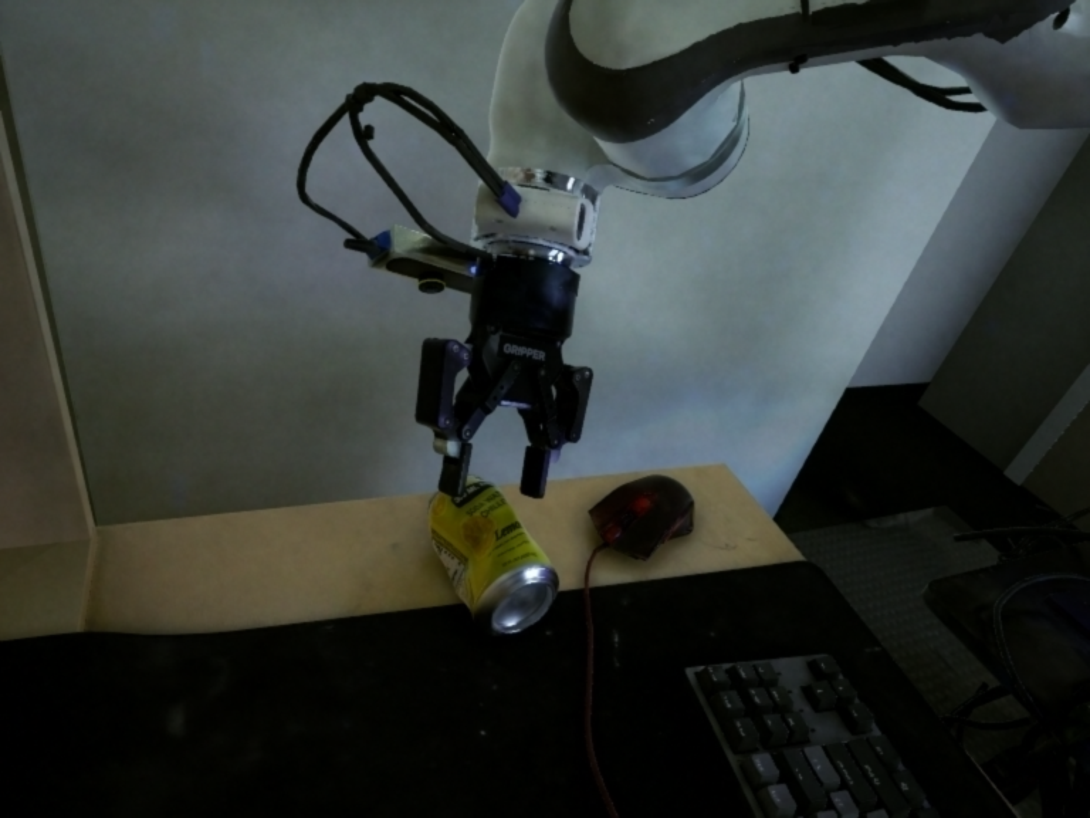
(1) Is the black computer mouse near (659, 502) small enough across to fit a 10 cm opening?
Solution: yes
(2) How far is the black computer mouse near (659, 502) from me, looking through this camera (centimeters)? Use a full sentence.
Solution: The camera sees the black computer mouse near (659, 502) at a depth of 61.0 cm.
